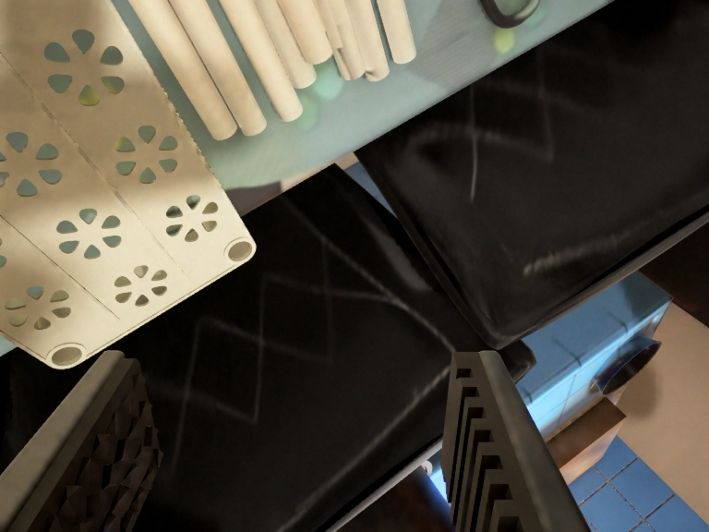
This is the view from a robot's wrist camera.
The rectangular block at (570,449) or the spot at (14,198): which one is nearer the camera?
Answer: the spot at (14,198)
Depth difference? the spot at (550,248) vs. the cream rod at (263,45). Report lengths in meters.
Answer: about 0.09 m
The spot at (177,490) — depth in meters?
Answer: about 0.38 m
Distance of the spot at (302,21) from the lens in meters?
Answer: about 0.25 m
Assess if the spot at (246,367) is at a larger distance from the camera than the spot at (699,465).
Answer: no
How far does the camera sit from the spot at (174,426) in meters?
Answer: about 0.39 m
Distance between the spot at (246,367) and the rectangular block at (570,449) please
Report lengths in meters.
Answer: about 0.93 m
